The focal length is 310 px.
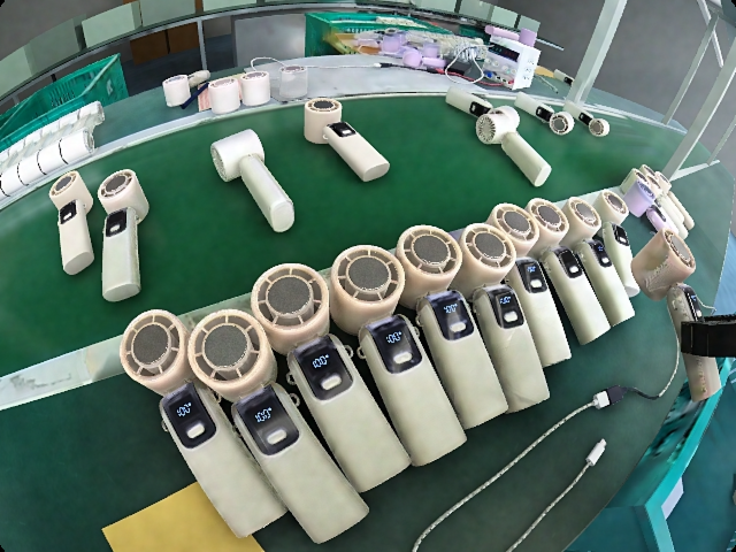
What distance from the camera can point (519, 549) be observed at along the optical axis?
15.9 cm

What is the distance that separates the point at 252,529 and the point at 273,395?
9.3 centimetres

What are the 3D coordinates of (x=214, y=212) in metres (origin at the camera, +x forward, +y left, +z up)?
(0.338, 0.183, 0.076)

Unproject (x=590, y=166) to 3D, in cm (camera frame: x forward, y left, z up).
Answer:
(55.6, -50.3, 24.8)

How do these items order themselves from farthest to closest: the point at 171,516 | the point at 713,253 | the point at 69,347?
1. the point at 713,253
2. the point at 69,347
3. the point at 171,516

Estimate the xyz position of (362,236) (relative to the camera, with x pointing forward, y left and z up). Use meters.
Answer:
(0.339, 0.006, 0.043)

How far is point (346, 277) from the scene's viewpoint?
225 mm

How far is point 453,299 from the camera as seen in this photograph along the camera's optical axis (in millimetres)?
241

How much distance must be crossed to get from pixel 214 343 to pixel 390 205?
263mm

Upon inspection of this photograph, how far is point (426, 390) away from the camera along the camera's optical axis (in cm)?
20.4

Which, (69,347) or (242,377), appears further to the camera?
(69,347)

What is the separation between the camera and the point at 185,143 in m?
0.425

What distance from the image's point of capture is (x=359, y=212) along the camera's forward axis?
361mm

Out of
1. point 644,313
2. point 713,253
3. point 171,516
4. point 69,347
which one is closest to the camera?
point 171,516

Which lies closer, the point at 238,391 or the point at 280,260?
the point at 238,391

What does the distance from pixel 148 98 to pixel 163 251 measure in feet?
1.811

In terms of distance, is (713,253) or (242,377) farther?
(713,253)

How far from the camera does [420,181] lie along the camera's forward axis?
0.411 meters

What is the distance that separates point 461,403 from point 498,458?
2.54 inches

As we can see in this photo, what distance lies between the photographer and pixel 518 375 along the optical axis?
0.718 feet

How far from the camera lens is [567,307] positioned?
279 millimetres

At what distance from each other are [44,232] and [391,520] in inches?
22.35

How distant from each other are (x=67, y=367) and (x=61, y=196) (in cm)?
23.7
